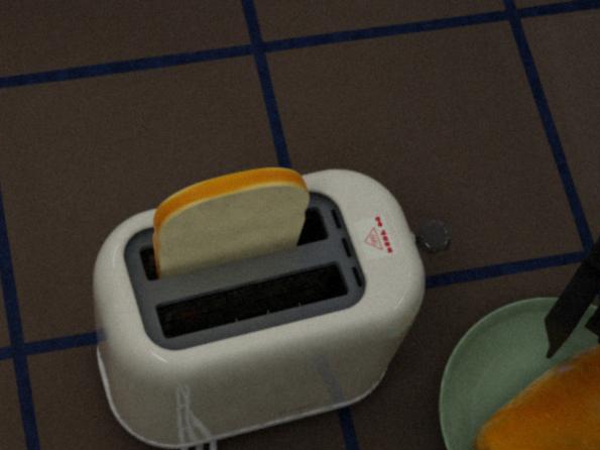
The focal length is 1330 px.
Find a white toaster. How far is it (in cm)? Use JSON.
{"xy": [351, 328], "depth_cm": 89.0}
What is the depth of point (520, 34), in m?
1.185
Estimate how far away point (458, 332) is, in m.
1.076
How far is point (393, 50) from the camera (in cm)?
116.8
